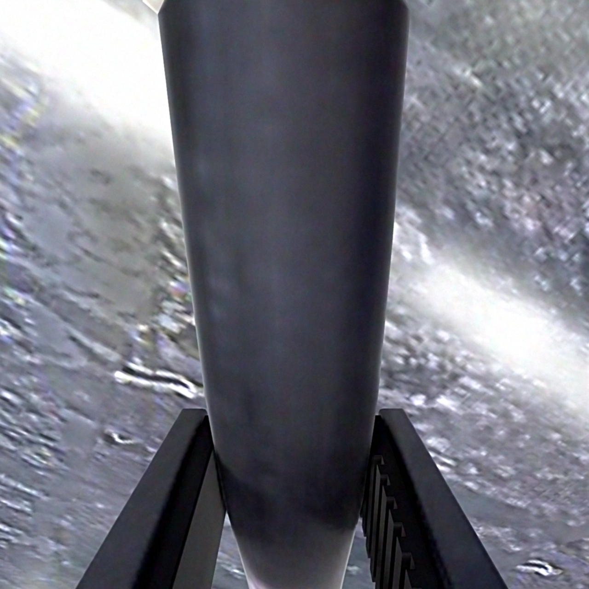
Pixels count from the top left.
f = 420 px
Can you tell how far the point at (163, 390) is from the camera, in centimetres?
About 15.0 cm.
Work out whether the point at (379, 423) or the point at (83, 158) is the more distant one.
The point at (83, 158).
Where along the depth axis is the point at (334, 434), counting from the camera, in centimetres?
About 5.5 cm.
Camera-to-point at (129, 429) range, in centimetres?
About 15.9 cm.
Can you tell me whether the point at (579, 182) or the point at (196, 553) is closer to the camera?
The point at (196, 553).
